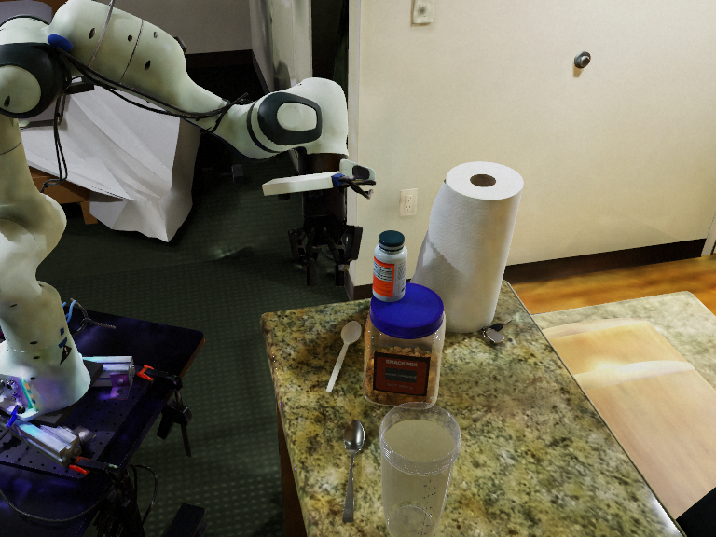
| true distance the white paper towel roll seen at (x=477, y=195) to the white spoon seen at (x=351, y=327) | 0.3 m |
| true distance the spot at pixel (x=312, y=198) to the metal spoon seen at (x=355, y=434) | 0.4 m |
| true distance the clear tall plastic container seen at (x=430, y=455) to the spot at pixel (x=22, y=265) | 0.7 m |
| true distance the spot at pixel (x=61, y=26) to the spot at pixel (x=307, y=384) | 0.7 m |
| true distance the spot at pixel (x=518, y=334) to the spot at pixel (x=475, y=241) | 0.2 m |
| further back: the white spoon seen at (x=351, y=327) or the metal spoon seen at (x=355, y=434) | the white spoon |
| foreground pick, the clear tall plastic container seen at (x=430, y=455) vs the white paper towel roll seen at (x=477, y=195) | the clear tall plastic container |
